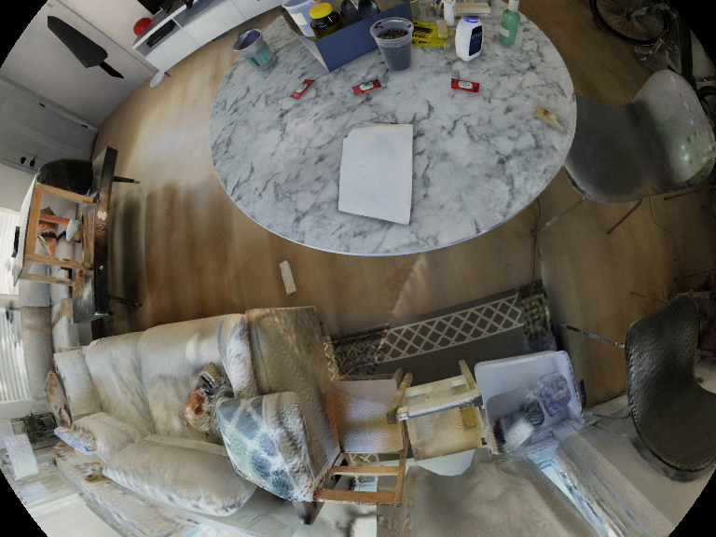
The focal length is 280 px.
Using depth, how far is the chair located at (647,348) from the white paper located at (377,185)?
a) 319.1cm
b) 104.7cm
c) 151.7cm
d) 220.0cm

b

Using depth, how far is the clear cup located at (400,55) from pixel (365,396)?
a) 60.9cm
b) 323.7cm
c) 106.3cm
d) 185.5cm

c

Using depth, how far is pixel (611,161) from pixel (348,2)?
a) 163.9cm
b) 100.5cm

b

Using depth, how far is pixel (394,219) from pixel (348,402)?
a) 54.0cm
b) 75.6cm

b

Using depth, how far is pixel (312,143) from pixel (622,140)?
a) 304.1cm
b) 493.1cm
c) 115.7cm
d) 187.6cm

c

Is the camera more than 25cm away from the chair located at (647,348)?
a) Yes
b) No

a

